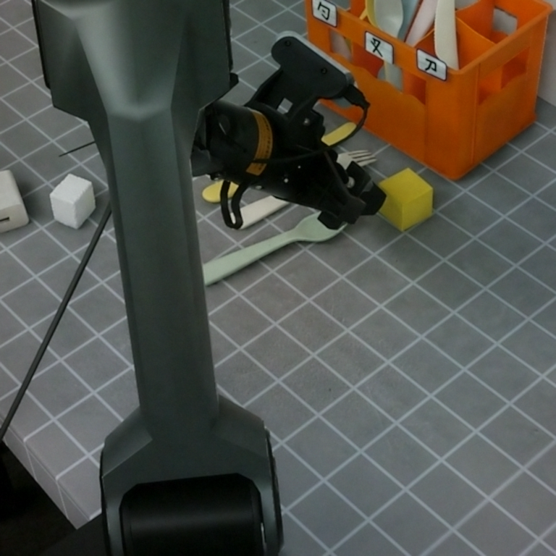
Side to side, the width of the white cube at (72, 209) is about 48 mm.
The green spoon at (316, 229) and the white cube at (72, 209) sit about 220 mm from each other.
